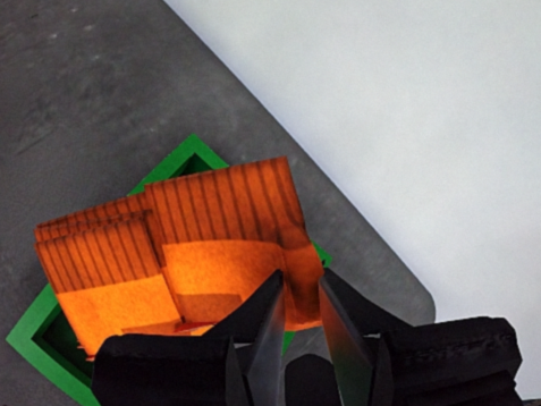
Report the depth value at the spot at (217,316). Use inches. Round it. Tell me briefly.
The spot at (217,316) lies at roughly 7 inches from the camera.

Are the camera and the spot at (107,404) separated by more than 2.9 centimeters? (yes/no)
yes

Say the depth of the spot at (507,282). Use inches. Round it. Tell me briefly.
The spot at (507,282) lies at roughly 22 inches from the camera.

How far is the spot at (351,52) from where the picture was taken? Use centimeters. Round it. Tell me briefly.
The spot at (351,52) sits 47 centimeters from the camera.

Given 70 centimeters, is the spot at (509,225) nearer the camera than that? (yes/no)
yes

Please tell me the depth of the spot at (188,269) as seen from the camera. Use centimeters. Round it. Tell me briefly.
The estimated depth of the spot at (188,269) from the camera is 16 centimeters.

